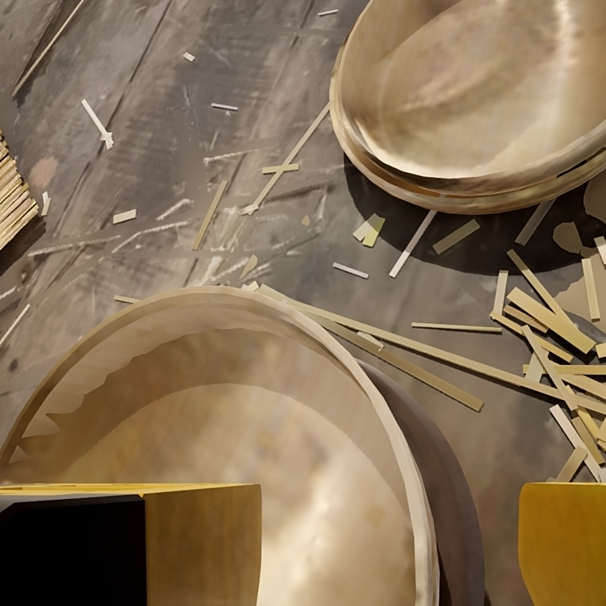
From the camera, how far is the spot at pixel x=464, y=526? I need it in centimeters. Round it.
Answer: 18 cm from the camera.
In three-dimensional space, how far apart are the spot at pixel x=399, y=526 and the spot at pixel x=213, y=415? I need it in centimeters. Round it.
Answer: Around 8 cm, point to point.
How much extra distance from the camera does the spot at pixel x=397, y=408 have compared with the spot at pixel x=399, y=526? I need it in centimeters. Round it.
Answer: The gap is 3 cm.
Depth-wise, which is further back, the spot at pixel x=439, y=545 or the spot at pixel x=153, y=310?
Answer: Probably the spot at pixel x=153, y=310.
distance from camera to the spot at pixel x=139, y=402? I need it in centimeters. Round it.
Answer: The depth is 22 cm.
